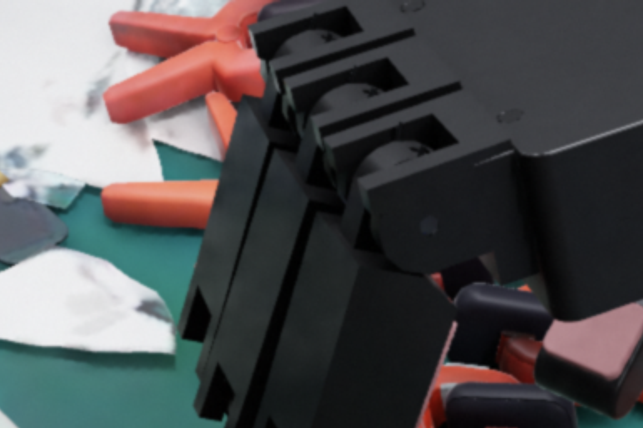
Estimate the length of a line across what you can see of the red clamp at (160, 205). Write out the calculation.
True span ≈ 1.5 cm
Endpoints: (160, 180), (160, 225)
Apparent span = 225 - 180 = 45 px
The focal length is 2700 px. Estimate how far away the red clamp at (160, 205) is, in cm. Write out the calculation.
Depth = focal length × true span / apparent span = 2700 × 1.5 / 45 = 90.0 cm
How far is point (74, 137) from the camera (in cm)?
95.3
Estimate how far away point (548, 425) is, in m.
0.828
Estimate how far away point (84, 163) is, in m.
0.944
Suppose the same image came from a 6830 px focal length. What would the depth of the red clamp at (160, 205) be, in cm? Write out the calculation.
Depth = focal length × true span / apparent span = 6830 × 1.5 / 45 = 227.7 cm
